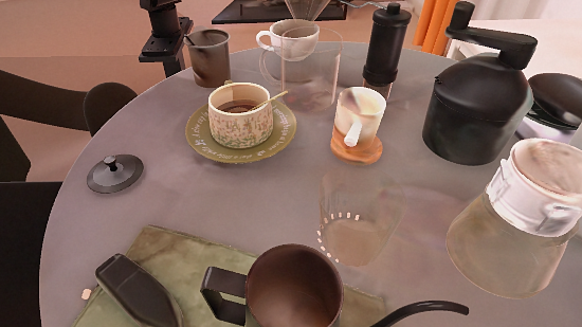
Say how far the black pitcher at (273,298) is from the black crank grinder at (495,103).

0.336 metres

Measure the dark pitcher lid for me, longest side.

0.073 metres

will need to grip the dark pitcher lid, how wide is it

0.049 metres

